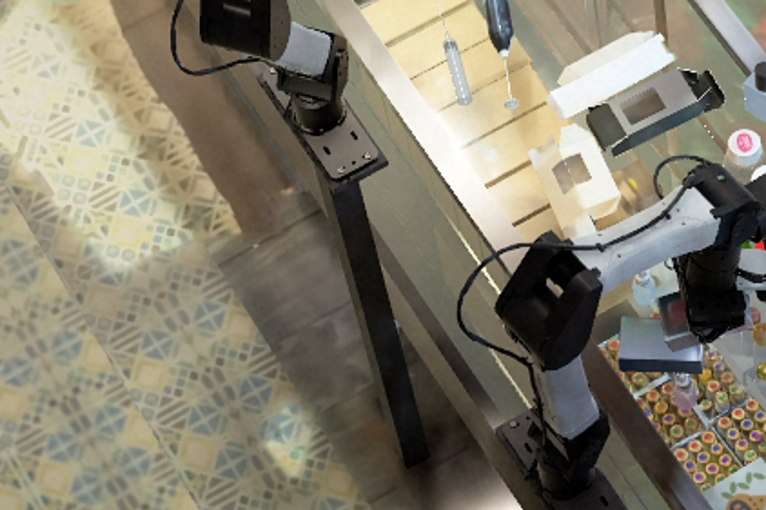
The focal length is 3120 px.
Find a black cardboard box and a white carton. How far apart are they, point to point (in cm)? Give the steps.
Black cardboard box: pixel (621, 120), depth ≈ 393.1 cm
White carton: pixel (572, 193), depth ≈ 389.9 cm
Gap in the image plane ≈ 11.2 cm
Depth gap = 393.1 - 389.9 = 3.2 cm
Straight-line distance = √(gap in the image plane² + depth gap²) = √(11.2² + 3.2²) = 11.6 cm
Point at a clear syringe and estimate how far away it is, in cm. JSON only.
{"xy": [458, 71], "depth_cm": 401.3}
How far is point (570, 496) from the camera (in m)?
3.692
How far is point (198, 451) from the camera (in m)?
4.891
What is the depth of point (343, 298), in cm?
499.8
